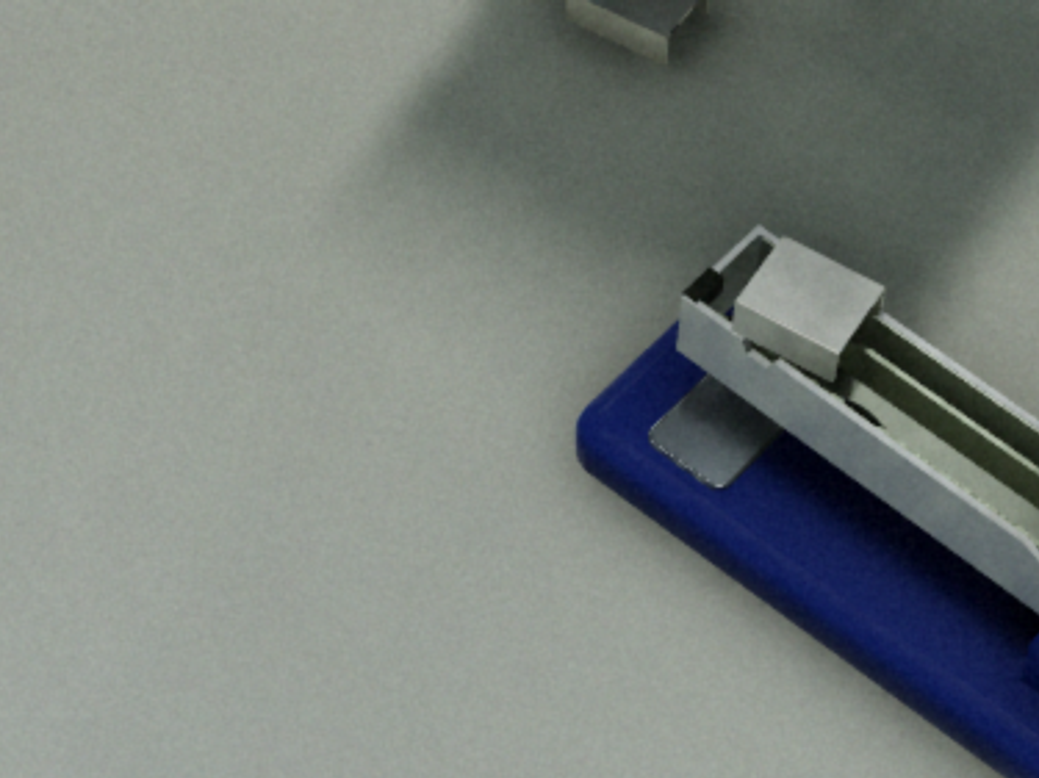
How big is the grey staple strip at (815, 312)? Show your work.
Real size ~ 1.4 cm
Opposite edges: (750, 280), (854, 332)
Size in the image = sqrt((854 - 750)**2 + (332 - 280)**2) = 116 px
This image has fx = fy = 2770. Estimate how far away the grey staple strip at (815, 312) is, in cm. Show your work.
Depth = focal length * real size / size in the image = 2770 * 1.4 / 116 = 33.4 cm
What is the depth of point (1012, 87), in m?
0.400
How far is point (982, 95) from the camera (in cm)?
39.9
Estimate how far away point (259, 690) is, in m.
0.346
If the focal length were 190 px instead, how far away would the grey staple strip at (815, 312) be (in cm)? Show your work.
Depth = focal length * real size / size in the image = 190 * 1.4 / 116 = 2.3 cm
